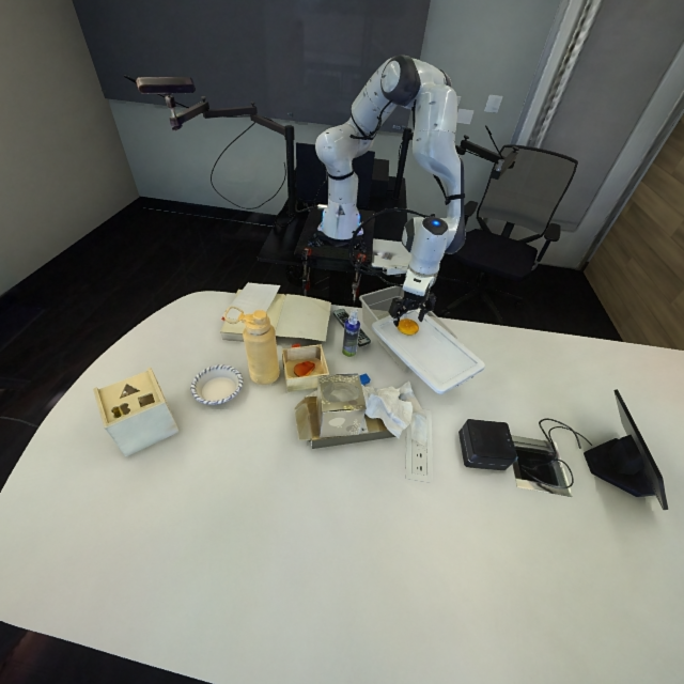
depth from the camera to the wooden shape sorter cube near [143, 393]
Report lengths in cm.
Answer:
92.9
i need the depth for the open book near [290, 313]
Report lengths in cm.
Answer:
132.6
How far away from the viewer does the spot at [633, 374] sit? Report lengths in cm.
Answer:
128.2
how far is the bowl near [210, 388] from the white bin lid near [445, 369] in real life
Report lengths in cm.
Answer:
72.4
